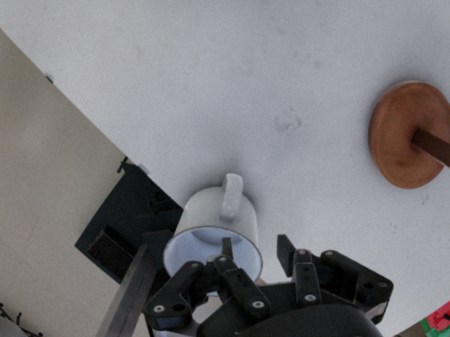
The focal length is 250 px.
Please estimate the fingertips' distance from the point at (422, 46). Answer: Close to 33.5 cm.
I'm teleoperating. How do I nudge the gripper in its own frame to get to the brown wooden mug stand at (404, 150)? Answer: 20.5 cm to the right, 9.2 cm up and 5.7 cm forward from the fingertips.
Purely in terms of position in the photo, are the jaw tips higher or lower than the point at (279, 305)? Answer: In the photo, the jaw tips appear higher than the point at (279, 305).
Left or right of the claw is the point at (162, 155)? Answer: My answer: left.
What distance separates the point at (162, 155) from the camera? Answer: The camera is 30.7 cm from the point at (162, 155).
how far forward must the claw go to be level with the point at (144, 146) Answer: 12.1 cm from the fingertips.
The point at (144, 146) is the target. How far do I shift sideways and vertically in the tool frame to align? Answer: To line the gripper up with the point at (144, 146) in its own frame, it should move 12.5 cm to the left and 8.2 cm up.
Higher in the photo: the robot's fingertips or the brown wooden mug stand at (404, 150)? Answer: In the photo, the brown wooden mug stand at (404, 150) appears higher than the robot's fingertips.
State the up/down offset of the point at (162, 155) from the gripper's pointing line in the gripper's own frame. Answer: Nudge it 7.0 cm up.
